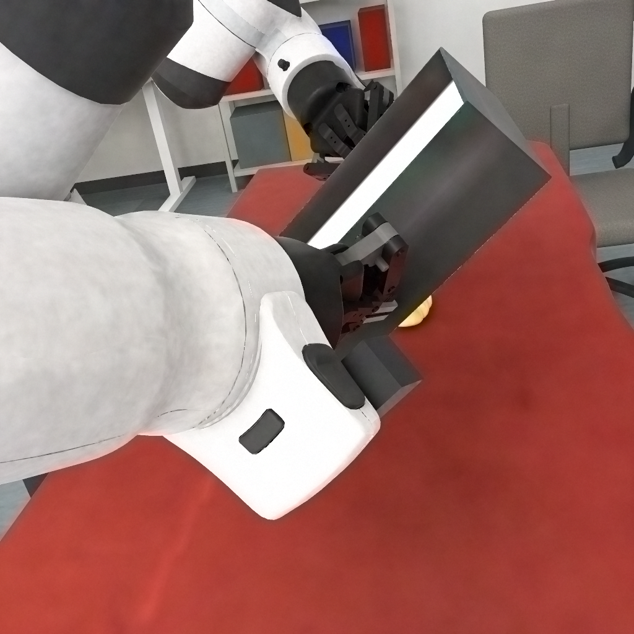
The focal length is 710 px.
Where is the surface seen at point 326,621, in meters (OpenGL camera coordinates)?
(0.007, -0.206, -0.480)

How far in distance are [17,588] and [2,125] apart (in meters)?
0.46

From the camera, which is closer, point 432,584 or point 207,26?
point 432,584

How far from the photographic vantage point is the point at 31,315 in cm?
18.0

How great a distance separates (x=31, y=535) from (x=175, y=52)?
52.1cm

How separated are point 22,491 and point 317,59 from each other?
1.58m

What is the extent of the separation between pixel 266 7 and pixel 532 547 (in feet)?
1.98

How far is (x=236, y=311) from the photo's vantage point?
25.4 centimetres

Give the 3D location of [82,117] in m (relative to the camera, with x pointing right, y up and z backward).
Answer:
(-0.076, 0.064, -0.228)

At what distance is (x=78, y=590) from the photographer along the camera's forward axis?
0.54 metres

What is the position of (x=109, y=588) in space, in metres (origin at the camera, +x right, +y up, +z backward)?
(-0.157, -0.206, -0.538)

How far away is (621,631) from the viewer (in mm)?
438

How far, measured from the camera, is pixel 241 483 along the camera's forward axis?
11.31 inches

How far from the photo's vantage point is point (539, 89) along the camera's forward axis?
7.230 ft

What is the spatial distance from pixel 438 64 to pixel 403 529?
407 millimetres

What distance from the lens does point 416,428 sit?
650mm

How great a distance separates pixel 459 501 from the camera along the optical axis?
21.99 inches

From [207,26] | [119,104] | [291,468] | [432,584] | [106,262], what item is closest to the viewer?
[106,262]

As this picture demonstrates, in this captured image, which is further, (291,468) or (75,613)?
(75,613)

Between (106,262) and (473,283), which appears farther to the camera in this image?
(473,283)

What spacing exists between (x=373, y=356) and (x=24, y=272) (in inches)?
5.69

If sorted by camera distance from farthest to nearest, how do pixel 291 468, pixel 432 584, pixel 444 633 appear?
pixel 432 584 > pixel 444 633 > pixel 291 468

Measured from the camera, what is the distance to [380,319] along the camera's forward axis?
0.46 metres
